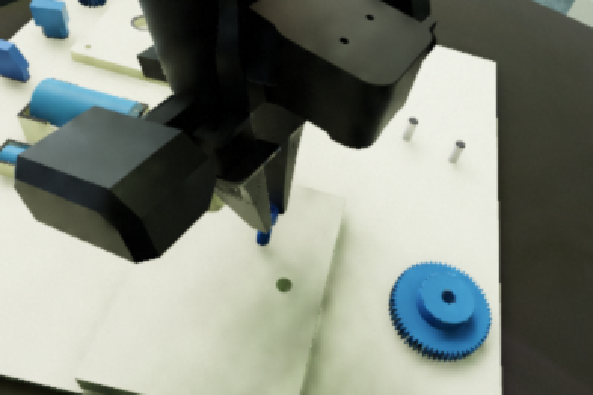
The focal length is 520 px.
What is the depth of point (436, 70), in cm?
47.7
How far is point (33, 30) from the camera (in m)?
0.396
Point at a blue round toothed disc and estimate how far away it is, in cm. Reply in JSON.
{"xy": [435, 323], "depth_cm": 29.6}
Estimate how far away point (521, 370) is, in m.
0.313
